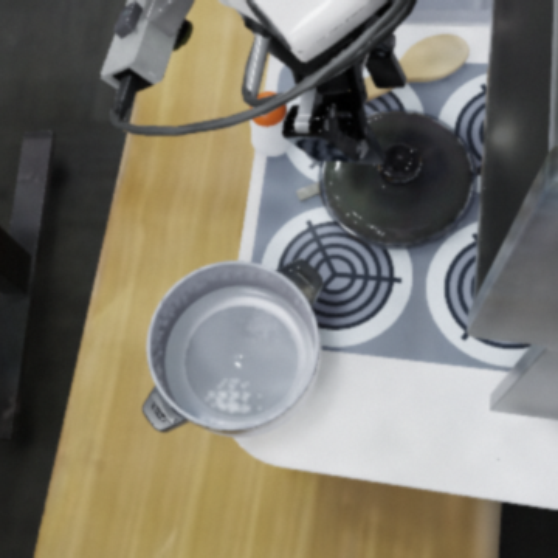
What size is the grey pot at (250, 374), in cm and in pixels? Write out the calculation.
Real size ≈ 12.8 cm
Edges: (230, 436), (234, 260)
Size in pixels = √((234 − 230)² + (436 − 260)²) = 176 px
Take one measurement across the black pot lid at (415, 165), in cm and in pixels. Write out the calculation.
Real size ≈ 11.8 cm
Edges: (349, 235), (452, 128)
Size in pixels = √((452 − 349)² + (235 − 128)²) = 149 px
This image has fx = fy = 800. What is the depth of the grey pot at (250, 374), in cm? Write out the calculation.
Distance = focal length × real size ÷ size in pixels = 800 × 12.8 ÷ 176 = 58.2 cm
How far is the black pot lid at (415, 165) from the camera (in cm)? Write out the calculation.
Distance = focal length × real size ÷ size in pixels = 800 × 11.8 ÷ 149 = 63.4 cm
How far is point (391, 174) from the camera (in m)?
0.610
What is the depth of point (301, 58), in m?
0.377
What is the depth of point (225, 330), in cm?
63.1
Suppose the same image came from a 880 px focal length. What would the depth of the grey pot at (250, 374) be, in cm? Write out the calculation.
Distance = focal length × real size ÷ size in pixels = 880 × 12.8 ÷ 176 = 64.0 cm
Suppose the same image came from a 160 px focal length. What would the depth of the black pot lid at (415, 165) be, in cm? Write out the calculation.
Distance = focal length × real size ÷ size in pixels = 160 × 11.8 ÷ 149 = 12.7 cm
